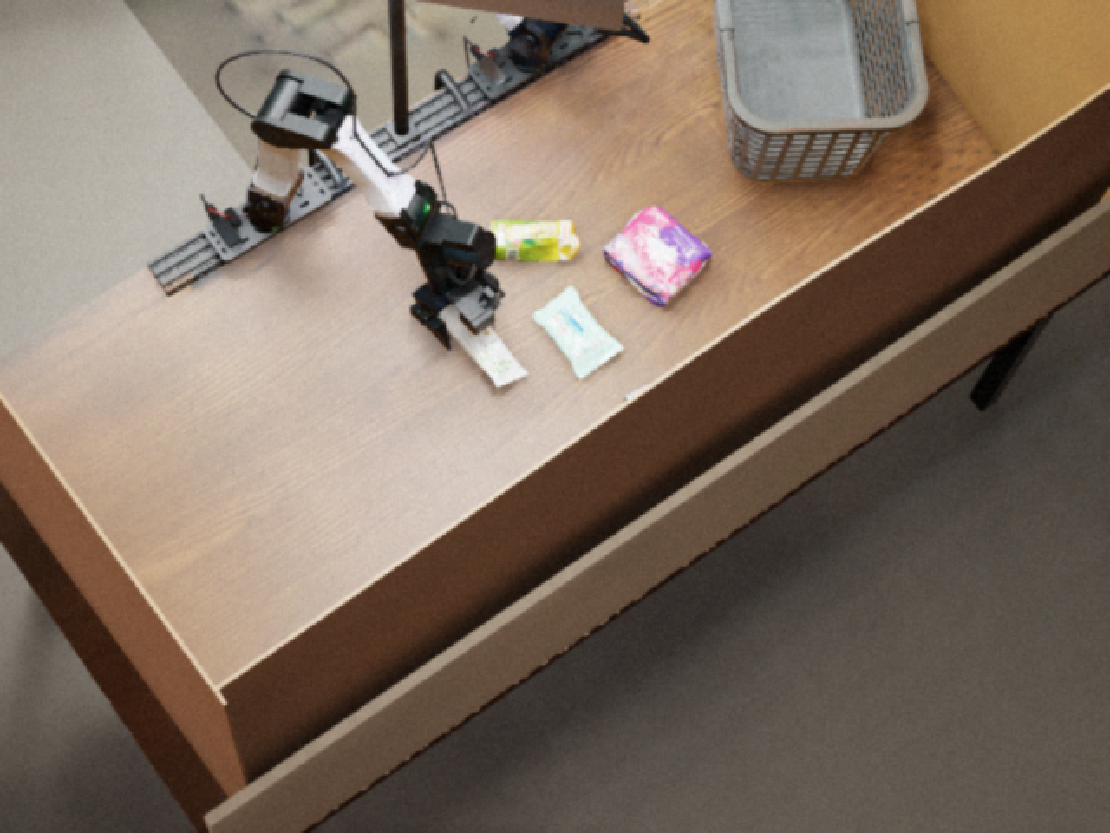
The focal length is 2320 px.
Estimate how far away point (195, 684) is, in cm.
269.5
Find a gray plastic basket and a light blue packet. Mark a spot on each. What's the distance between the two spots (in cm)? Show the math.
Gray plastic basket: at (769, 124), depth ~ 343.4 cm
Light blue packet: at (571, 327), depth ~ 357.1 cm
Difference in the image plane ~ 41.4 cm
Depth difference = 357.1 - 343.4 = 13.7 cm
Straight-line distance = sqrt(difference in the image plane**2 + depth difference**2) = sqrt(41.4**2 + 13.7**2) = 43.6 cm
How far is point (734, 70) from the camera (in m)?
3.462
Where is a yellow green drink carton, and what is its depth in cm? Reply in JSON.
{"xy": [550, 235], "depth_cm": 361.2}
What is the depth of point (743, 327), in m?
2.752
